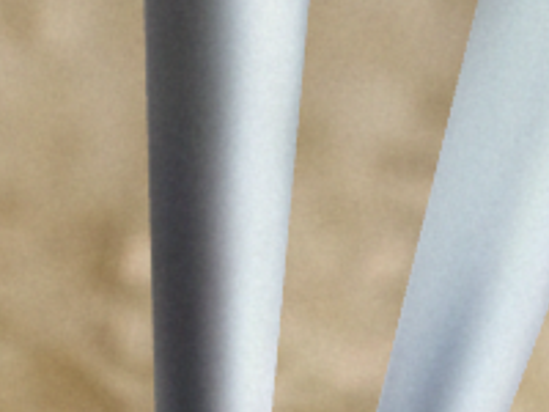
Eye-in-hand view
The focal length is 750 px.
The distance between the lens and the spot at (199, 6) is 4.8 cm.
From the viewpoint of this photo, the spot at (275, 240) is 5.8 cm away.
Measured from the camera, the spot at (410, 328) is 6.6 cm away.
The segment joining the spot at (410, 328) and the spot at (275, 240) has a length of 1.6 cm.
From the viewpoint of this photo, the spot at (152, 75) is 5.3 cm away.
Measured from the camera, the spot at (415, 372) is 6.7 cm away.
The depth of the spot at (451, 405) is 6.6 cm.
